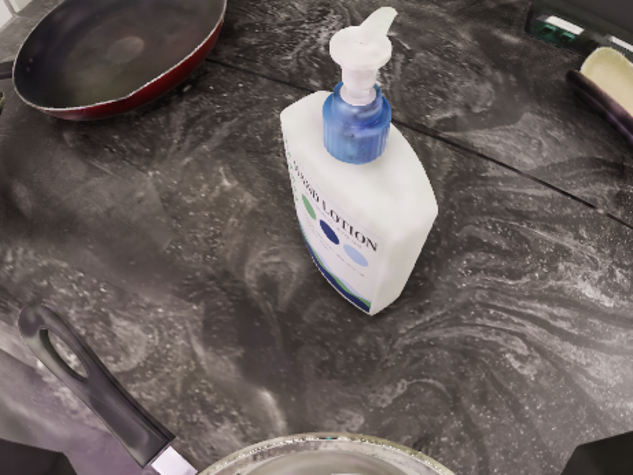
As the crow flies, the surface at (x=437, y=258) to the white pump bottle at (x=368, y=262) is 5 inches.
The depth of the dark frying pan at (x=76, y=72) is 18 inches.
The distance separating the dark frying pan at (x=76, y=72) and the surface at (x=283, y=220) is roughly 13 inches.
